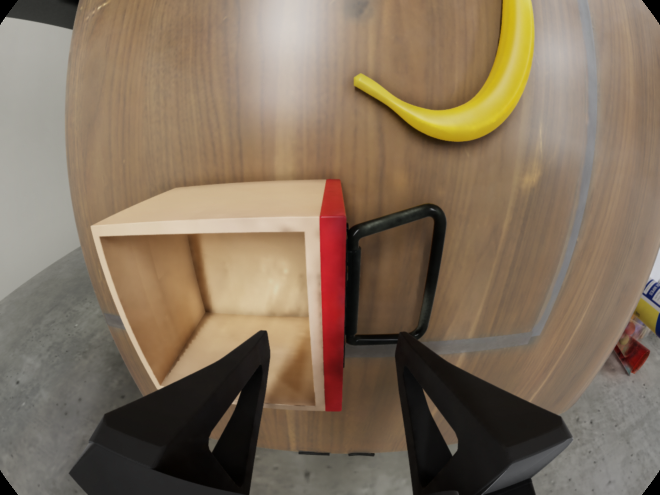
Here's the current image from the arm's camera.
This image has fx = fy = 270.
Query: The banana @ <503, 75> to the surface at <540, 348>, how far?
Result: The banana @ <503, 75> and the surface at <540, 348> sit about 289 millimetres from each other.
Query: Of the two, the banana @ <503, 75> and the surface at <341, 453>, which is closest to the camera?
Result: The nearer to the camera, of the banana @ <503, 75> and the surface at <341, 453>, is the banana @ <503, 75>.
Query: 300 millimetres: is the surface at <398, 51> farther than that from the camera?
Result: No.
Query: From where this photo was taken, how far away is the surface at <183, 250>?
Result: In this image, the depth of the surface at <183, 250> is roughly 184 millimetres.
